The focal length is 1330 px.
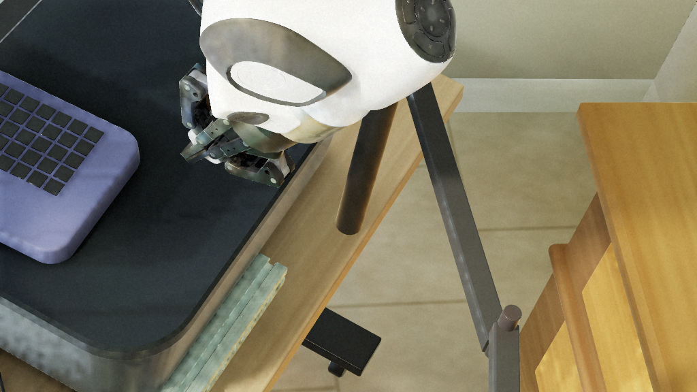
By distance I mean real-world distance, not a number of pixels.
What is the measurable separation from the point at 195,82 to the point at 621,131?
65.8 cm

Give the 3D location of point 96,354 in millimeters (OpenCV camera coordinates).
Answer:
(-242, 153, 1283)

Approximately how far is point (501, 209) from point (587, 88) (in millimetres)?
333

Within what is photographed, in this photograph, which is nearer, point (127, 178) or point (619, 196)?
point (127, 178)

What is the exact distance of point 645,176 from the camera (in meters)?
1.572

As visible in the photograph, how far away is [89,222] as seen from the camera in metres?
1.328

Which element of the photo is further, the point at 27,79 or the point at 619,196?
the point at 619,196

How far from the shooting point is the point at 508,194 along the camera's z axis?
2.617 m

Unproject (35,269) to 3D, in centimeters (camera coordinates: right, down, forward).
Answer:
(-30.6, 7.2, 130.5)

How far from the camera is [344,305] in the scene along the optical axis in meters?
2.412

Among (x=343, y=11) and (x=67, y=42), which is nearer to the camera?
(x=343, y=11)

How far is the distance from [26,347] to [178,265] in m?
0.200

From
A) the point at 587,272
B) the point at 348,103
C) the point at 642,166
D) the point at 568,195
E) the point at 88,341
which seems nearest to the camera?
the point at 348,103

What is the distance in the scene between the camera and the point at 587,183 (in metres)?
2.666

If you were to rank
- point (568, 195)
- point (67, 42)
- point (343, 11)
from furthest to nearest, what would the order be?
point (568, 195)
point (67, 42)
point (343, 11)

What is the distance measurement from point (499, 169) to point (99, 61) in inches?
52.02

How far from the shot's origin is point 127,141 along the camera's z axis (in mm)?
1379

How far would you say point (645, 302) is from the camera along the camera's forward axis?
1469mm

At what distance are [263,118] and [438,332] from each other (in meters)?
1.434

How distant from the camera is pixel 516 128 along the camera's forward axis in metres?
2.718

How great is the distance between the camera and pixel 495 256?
252.8cm

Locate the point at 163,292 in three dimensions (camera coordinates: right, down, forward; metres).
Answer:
(-0.182, 0.095, 1.313)

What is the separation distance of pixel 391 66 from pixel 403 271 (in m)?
1.551
